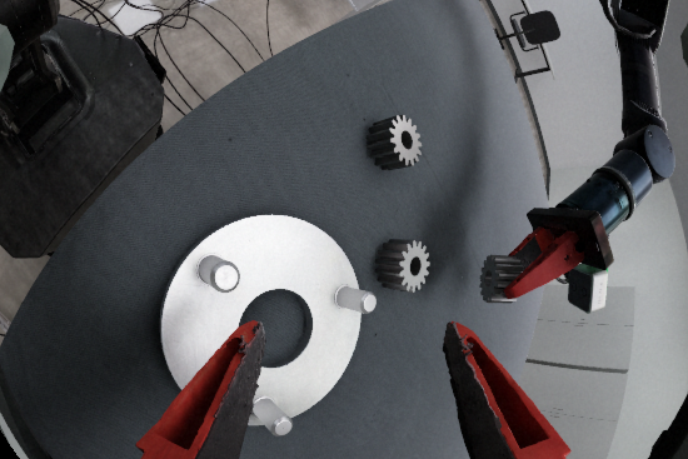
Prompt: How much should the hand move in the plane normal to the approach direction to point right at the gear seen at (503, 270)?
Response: Right 0.124 metres / down 0.041 metres.

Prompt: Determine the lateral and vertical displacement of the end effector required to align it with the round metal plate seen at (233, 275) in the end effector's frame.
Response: Left 0.053 metres / up 0.013 metres.

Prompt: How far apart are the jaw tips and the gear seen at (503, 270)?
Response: 0.171 metres.

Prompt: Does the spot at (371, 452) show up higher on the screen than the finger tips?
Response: No.

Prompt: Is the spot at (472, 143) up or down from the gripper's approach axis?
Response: Up.

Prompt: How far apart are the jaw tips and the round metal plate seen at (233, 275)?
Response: 0.061 metres.

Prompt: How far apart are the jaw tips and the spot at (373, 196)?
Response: 0.145 metres.

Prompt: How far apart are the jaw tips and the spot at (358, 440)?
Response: 0.194 metres.

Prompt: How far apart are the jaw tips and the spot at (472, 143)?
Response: 0.351 metres.

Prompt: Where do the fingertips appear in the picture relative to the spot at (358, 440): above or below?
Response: Above.

